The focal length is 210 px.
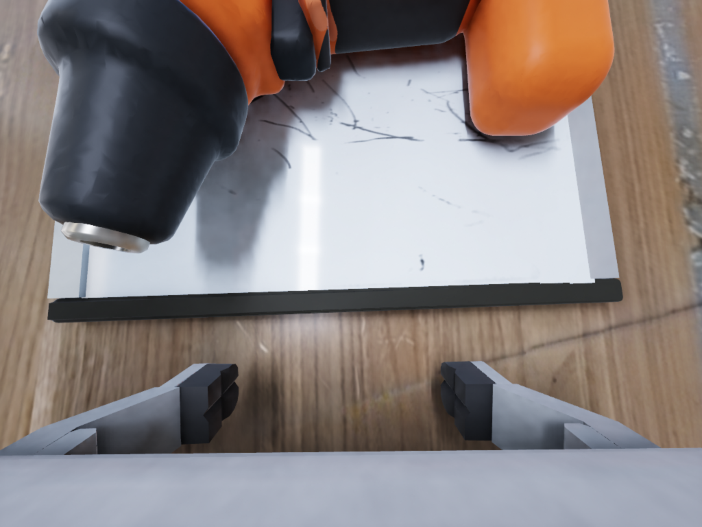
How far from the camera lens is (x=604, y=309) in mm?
115

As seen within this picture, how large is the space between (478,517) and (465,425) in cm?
5.1

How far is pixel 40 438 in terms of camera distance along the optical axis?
1.73 inches

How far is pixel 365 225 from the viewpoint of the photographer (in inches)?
4.22

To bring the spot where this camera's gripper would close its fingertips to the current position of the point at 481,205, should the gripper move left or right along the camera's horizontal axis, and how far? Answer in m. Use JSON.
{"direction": "right", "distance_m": 0.071}

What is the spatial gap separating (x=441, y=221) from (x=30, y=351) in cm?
22.2

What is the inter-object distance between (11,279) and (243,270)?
128mm

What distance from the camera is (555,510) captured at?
0.024m

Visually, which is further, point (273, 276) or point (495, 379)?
point (273, 276)

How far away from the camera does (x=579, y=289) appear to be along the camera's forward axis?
0.105 metres

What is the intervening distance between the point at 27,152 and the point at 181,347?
0.143 metres

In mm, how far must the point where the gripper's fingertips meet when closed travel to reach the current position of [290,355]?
39

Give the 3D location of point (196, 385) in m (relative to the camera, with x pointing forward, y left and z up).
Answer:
(0.064, 0.047, -0.037)

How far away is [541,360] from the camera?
0.112 meters

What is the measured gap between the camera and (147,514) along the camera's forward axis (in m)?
0.024

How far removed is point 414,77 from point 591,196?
0.112 m

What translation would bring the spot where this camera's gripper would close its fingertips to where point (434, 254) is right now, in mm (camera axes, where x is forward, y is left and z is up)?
(23, -46, 50)

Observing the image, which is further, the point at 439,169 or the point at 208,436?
the point at 439,169

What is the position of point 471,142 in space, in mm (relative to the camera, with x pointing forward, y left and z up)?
(112, -64, 64)

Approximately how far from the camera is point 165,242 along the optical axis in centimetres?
10.5

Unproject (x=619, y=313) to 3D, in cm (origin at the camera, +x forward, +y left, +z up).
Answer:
(11.5, -14.5, -2.7)

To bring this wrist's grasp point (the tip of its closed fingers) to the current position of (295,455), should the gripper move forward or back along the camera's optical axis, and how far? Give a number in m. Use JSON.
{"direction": "back", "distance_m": 0.051}

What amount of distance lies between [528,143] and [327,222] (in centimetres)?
11.4

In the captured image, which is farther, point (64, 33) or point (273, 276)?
point (273, 276)

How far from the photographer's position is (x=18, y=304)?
4.41 inches
